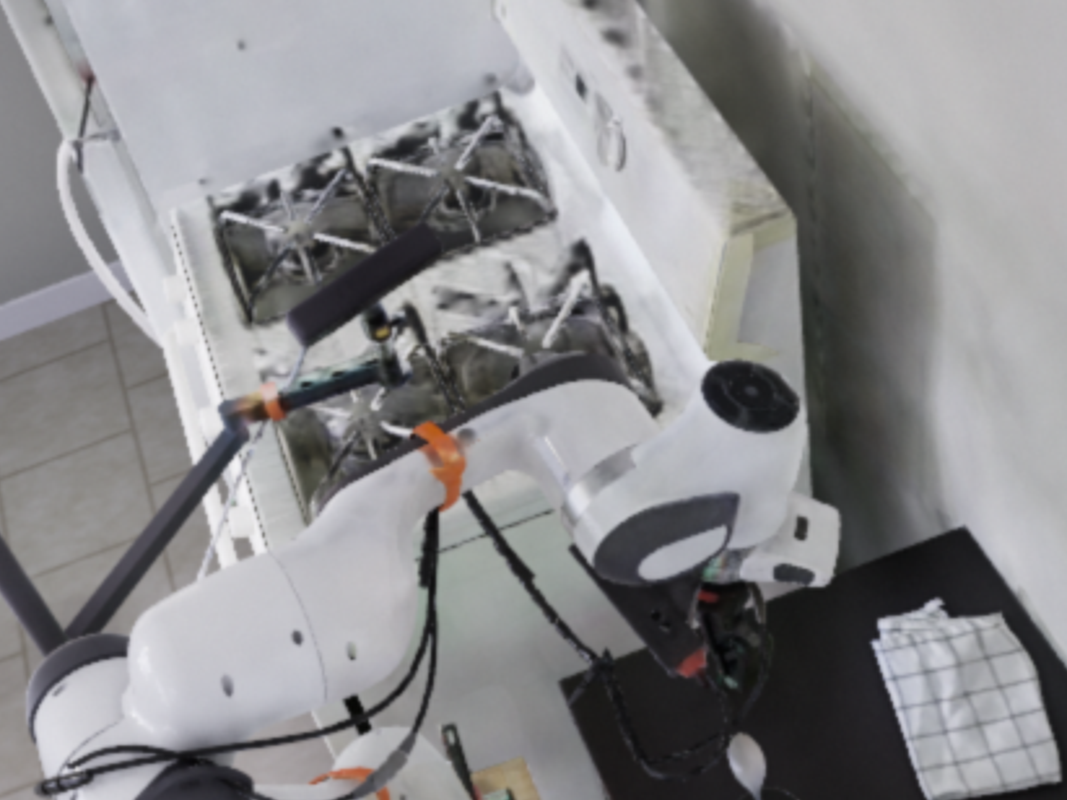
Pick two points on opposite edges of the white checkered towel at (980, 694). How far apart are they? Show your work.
True size ~ 15.2 cm
Edge pixels: (901, 721), (1037, 676)
Apparent size = sqrt((1037 - 901)**2 + (721 - 676)**2) = 143 px
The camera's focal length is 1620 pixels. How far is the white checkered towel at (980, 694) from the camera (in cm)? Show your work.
Distance = focal length * true size / apparent size = 1620 * 15.2 / 143 = 172.2 cm
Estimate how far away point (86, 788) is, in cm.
104.4
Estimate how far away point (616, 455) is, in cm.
111.5
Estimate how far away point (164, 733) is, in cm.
103.4
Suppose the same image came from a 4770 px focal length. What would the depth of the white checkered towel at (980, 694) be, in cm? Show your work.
Distance = focal length * true size / apparent size = 4770 * 15.2 / 143 = 507.0 cm
